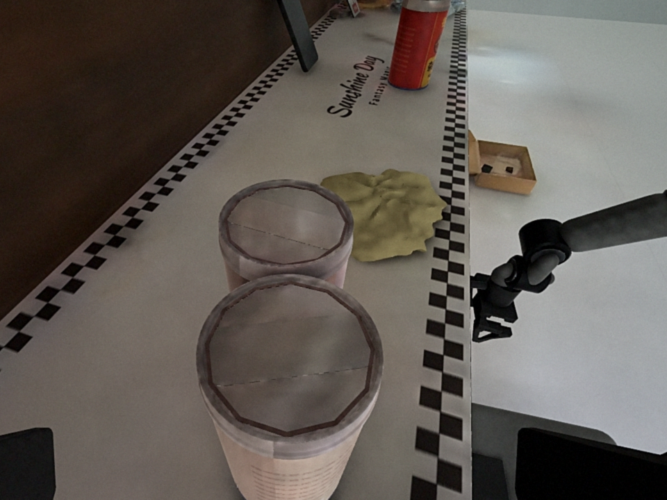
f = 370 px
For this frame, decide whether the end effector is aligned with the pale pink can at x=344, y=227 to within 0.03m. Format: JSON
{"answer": false}
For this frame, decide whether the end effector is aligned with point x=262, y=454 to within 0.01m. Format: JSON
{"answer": false}
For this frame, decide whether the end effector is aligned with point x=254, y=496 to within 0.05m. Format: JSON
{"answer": false}
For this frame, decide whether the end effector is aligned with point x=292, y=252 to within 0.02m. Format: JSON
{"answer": false}
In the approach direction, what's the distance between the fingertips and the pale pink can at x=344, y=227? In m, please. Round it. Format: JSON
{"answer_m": 0.11}
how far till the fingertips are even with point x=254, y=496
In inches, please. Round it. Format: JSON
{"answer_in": 4}
